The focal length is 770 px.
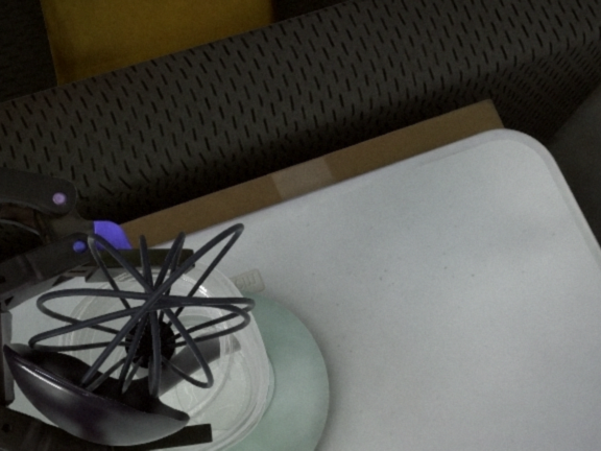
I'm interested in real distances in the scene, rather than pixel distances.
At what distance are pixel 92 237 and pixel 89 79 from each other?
507 millimetres

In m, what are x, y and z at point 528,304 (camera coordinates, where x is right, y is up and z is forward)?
(0.175, -0.061, 0.590)

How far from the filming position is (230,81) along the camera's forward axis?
0.695 metres

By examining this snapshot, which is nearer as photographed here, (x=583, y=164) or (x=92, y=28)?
(x=92, y=28)

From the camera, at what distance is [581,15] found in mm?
734

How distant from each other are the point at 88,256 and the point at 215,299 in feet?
0.293

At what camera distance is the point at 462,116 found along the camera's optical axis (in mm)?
682

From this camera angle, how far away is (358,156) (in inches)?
26.06

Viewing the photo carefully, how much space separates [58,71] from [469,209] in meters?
0.465

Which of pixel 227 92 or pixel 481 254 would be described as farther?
pixel 227 92

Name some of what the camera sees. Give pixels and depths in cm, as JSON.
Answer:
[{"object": "black whisk", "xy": [154, 336], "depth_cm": 19.9}]

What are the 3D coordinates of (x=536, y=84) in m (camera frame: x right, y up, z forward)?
(0.243, 0.146, 0.789)

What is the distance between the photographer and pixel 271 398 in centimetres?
48.3

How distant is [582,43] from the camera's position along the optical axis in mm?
735

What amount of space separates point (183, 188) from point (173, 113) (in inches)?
2.94

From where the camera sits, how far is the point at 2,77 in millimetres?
865

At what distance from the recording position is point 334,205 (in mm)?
604
